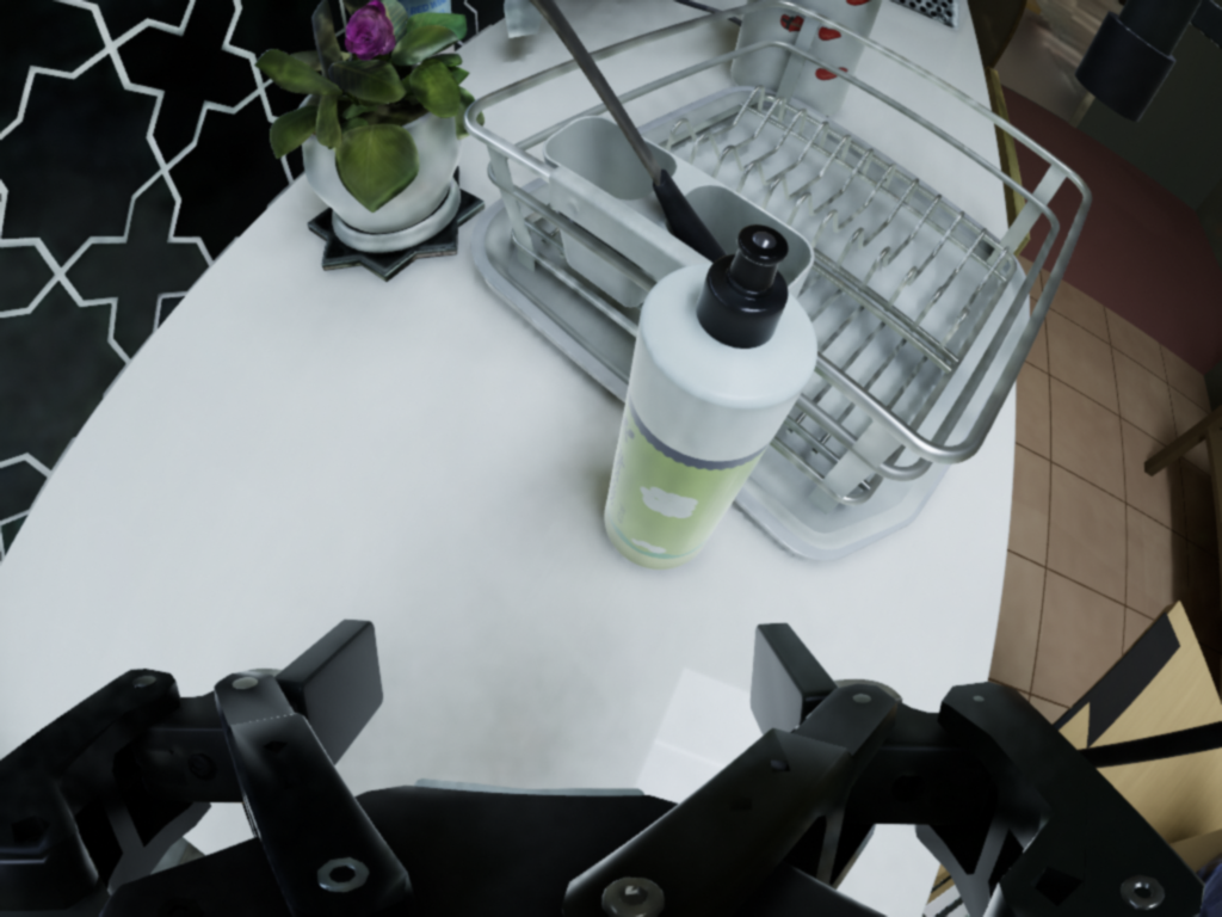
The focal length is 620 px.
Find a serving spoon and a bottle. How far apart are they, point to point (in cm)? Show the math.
Serving spoon: pixel (686, 223), depth: about 27.5 cm
Bottle: pixel (695, 473), depth: about 23.2 cm
Gap across the image: about 11.5 cm
Depth gap = 27.5 - 23.2 = 4.3 cm
Total distance = sqrt(gap across the image^2 + depth gap^2) = sqrt(11.5^2 + 4.3^2) = 12.3 cm
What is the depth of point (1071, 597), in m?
1.313
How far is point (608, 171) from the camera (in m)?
0.345
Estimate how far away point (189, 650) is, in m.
0.292
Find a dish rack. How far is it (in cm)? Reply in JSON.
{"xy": [857, 465], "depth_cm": 29.4}
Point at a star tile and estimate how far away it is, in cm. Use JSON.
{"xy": [436, 245], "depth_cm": 43.0}
